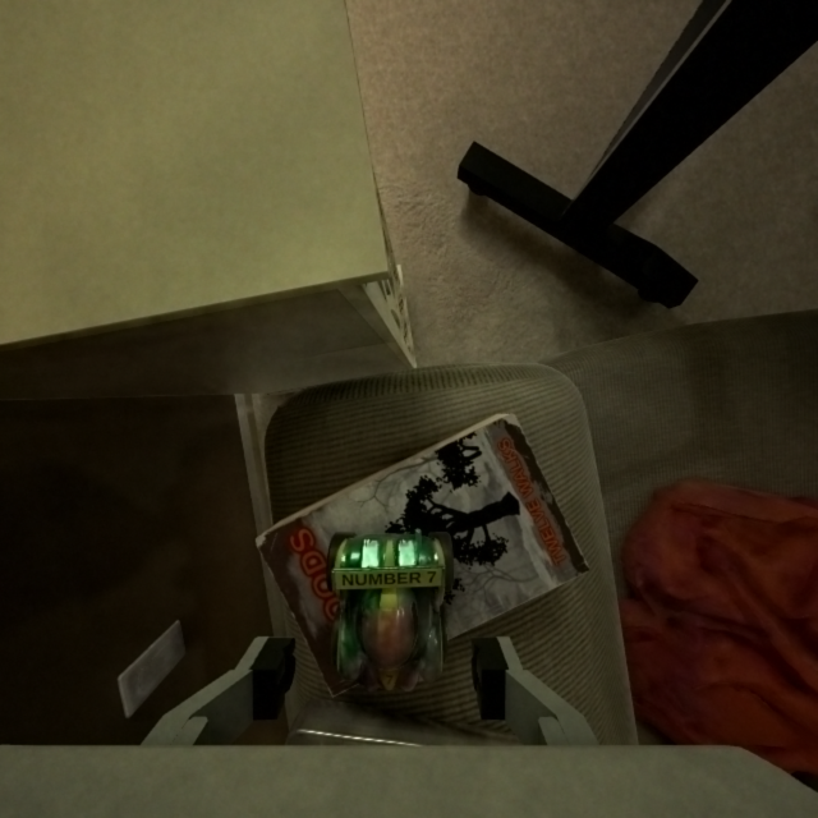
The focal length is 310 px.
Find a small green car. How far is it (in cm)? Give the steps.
Location: (409, 635)
Edges: (389, 534), (389, 689)
Apparent size = 689 − 534 = 155 px
True size ≈ 7.3 cm
Depth = focal length × true size / apparent size = 310 × 7.3 / 155 = 14.6 cm
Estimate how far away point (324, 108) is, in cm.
13.7
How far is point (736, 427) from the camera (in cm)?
44.9
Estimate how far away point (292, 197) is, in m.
0.140
